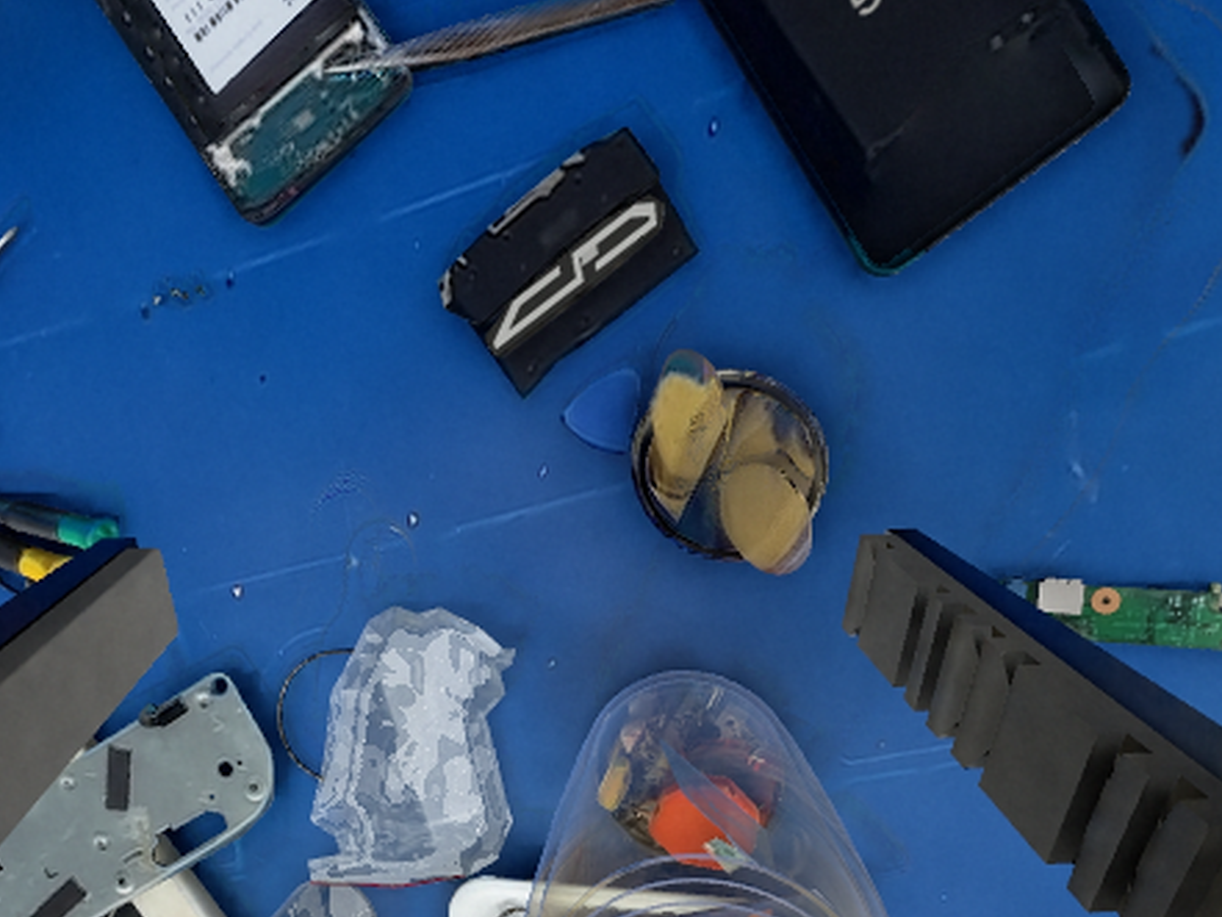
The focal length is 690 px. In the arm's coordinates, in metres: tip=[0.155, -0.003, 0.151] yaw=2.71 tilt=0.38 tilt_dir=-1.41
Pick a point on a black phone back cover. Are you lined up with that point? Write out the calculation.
Black phone back cover: pixel (924, 95)
Going straight down, the gripper lands at: (618, 506)
Gap right in the picture ≈ 0.095 m
Gap up in the picture ≈ 0.130 m
Picture right, in the arm's axes = (cos(yaw), sin(yaw)) = (cos(2.71), sin(2.71)) = (-0.908, 0.418)
Picture up, in the arm's axes = (-sin(yaw), cos(yaw)) = (-0.418, -0.908)
Move = gap right × picture right + gap up × picture up = 0.095 × (-0.908, 0.418) + 0.130 × (-0.418, -0.908) = (-0.141, -0.078) m
Goal = tip + move = (0.155, -0.003) + (-0.141, -0.078) = (0.014, -0.081) m
Distance to move = √((-0.141)² + (-0.078)²) = 0.161 m
Lined up (within 0.02 m)? 0.161 ≥ 0.02, so no
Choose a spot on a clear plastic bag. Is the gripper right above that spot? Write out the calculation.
Clear plastic bag: pixel (405, 710)
Going straight down, the gripper lands at: (618, 506)
Gap right in the picture ≈ -0.076 m
Gap up in the picture ≈ -0.074 m
Picture right, in the arm's axes = (cos(yaw), sin(yaw)) = (cos(2.71), sin(2.71)) = (-0.908, 0.418)
Picture up, in the arm's axes = (-sin(yaw), cos(yaw)) = (-0.418, -0.908)
Move = gap right × picture right + gap up × picture up = -0.076 × (-0.908, 0.418) + (-0.074) × (-0.418, -0.908) = (0.100, 0.035) m
Goal = tip + move = (0.155, -0.003) + (0.100, 0.035) = (0.255, 0.032) m
Distance to move = √(0.100² + 0.035²) = 0.106 m
Lined up (within 0.02 m)? 0.106 ≥ 0.02, so no
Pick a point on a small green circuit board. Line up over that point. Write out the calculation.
Small green circuit board: pixel (1145, 627)
Going straight down, the gripper lands at: (618, 506)
Gap right in the picture ≈ 0.167 m
Gap up in the picture ≈ -0.038 m
Picture right, in the arm's axes = (cos(yaw), sin(yaw)) = (cos(2.71), sin(2.71)) = (-0.908, 0.418)
Picture up, in the arm's axes = (-sin(yaw), cos(yaw)) = (-0.418, -0.908)
Move = gap right × picture right + gap up × picture up = 0.167 × (-0.908, 0.418) + (-0.038) × (-0.418, -0.908) = (-0.136, 0.104) m
Goal = tip + move = (0.155, -0.003) + (-0.136, 0.104) = (0.019, 0.101) m
Distance to move = √((-0.136)² + 0.104²) = 0.171 m
Lined up before the move (within 0.02 m)? 0.171 ≥ 0.02, so no
